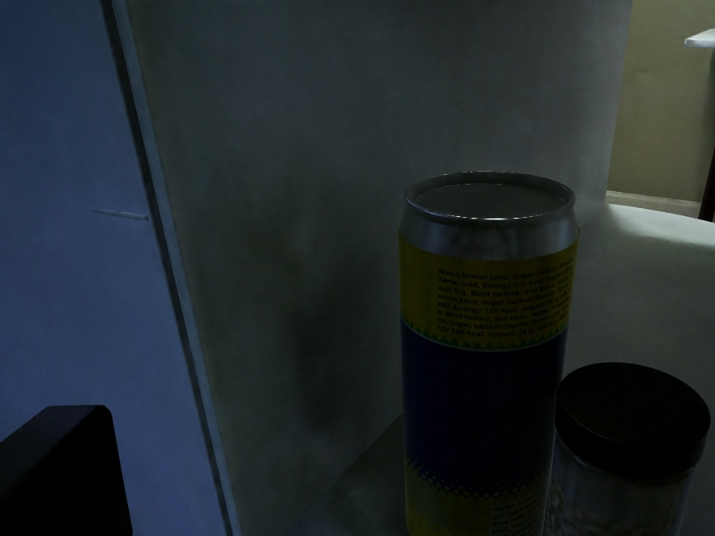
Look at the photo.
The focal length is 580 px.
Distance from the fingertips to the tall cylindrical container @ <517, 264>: 0.086 m.
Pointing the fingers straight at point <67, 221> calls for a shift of 0.117 m left and 0.012 m up.
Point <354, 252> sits 0.168 m from the gripper's fingertips.
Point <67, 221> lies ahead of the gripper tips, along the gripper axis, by 0.118 m.
